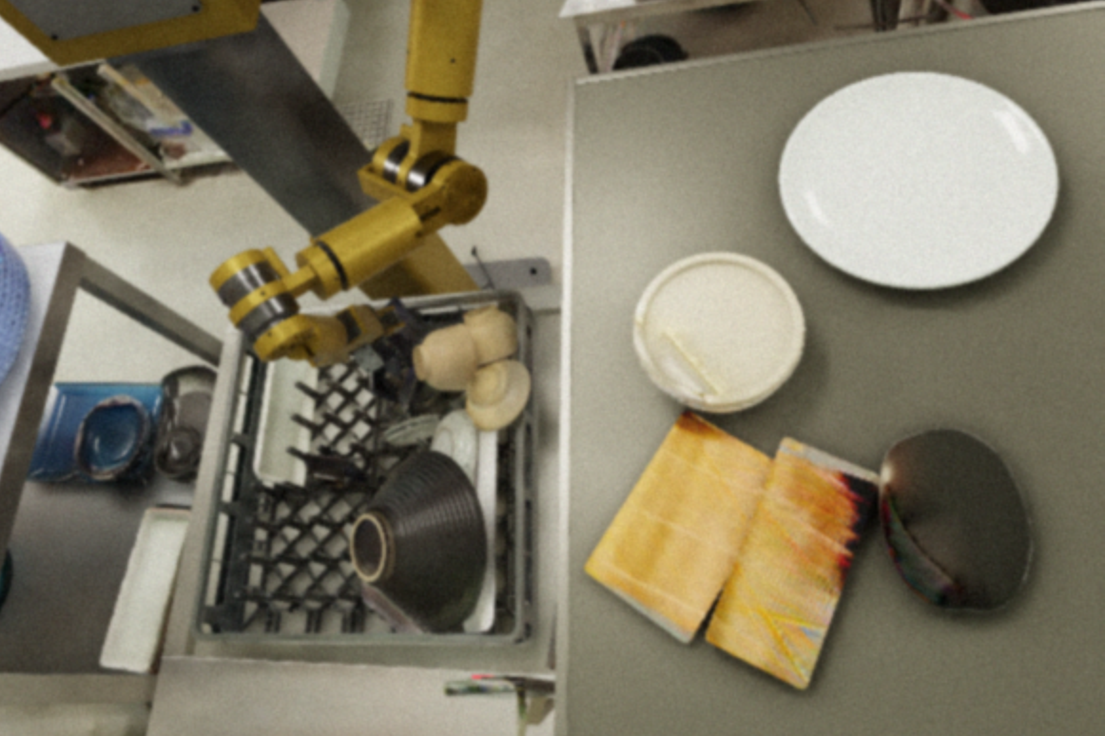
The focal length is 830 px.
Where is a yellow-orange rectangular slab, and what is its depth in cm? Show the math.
Pixel: (790, 611)
Endpoints: (754, 665), (836, 456)
Size in pixels = sqrt((836 - 754)^2 + (665 - 456)^2) = 225 px
Actual size: about 15.6 cm
Depth = focal length * actual size / size in pixels = 830 * 15.6 / 225 = 57.5 cm
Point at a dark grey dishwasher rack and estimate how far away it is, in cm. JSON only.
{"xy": [232, 581], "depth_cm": 125.2}
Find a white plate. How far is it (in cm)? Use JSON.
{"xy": [955, 210], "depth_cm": 66.2}
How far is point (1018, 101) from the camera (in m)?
0.695
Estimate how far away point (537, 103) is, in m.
2.530
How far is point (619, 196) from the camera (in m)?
0.765
